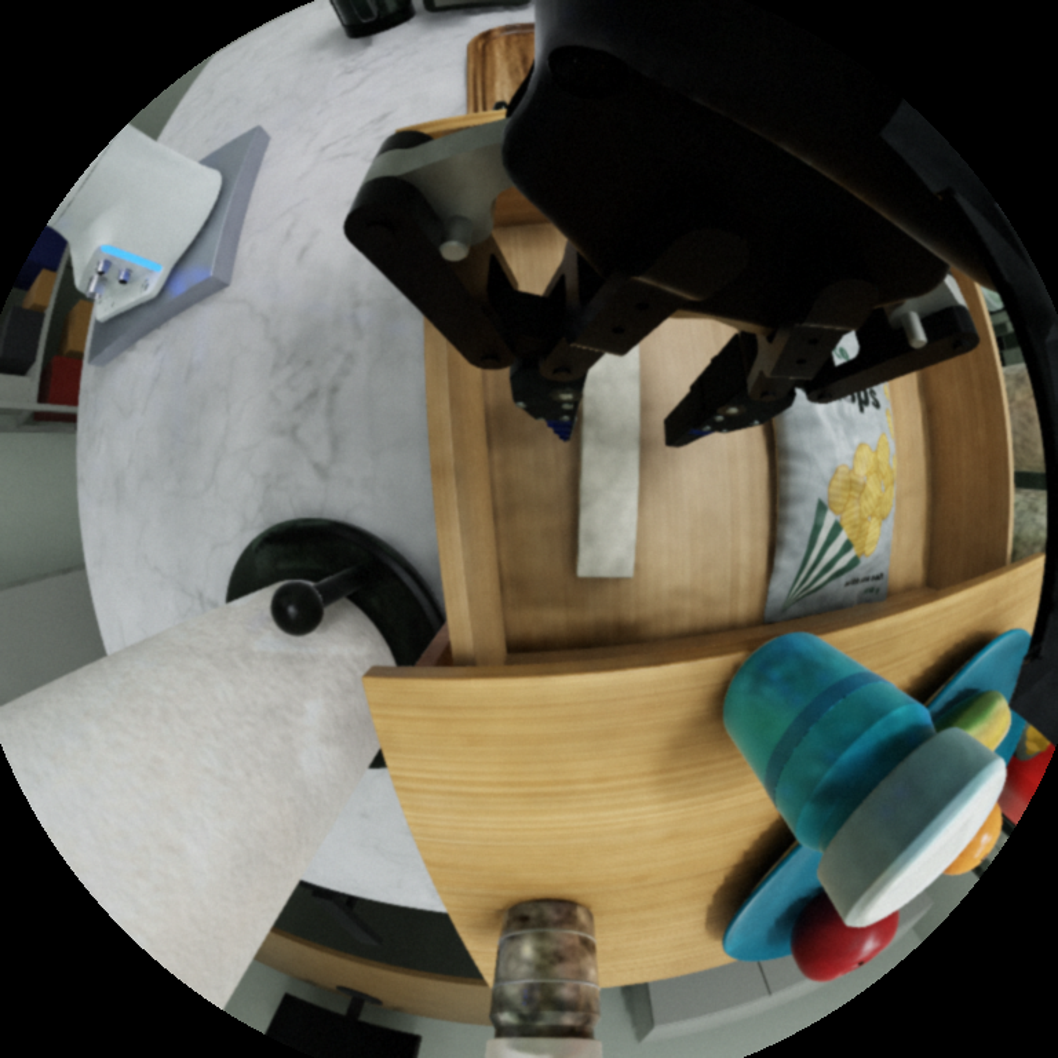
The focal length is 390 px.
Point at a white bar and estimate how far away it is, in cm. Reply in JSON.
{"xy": [617, 470], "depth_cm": 19.1}
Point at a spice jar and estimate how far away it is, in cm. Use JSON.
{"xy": [561, 967], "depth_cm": 8.2}
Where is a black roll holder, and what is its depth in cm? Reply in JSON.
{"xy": [408, 608], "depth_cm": 24.8}
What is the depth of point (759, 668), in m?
0.093
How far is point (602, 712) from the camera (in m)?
0.107
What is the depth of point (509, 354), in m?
0.088
